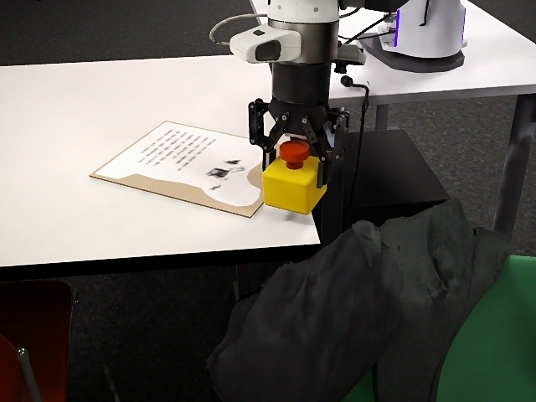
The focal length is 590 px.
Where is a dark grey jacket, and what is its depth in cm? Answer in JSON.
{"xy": [334, 301], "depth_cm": 67.3}
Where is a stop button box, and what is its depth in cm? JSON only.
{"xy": [286, 190], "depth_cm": 78.4}
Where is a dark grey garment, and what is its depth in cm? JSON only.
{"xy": [441, 270], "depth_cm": 71.8}
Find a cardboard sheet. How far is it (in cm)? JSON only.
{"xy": [198, 166], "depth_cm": 95.9}
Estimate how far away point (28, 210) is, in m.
0.866
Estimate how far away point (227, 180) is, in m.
0.921
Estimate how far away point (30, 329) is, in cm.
105.0
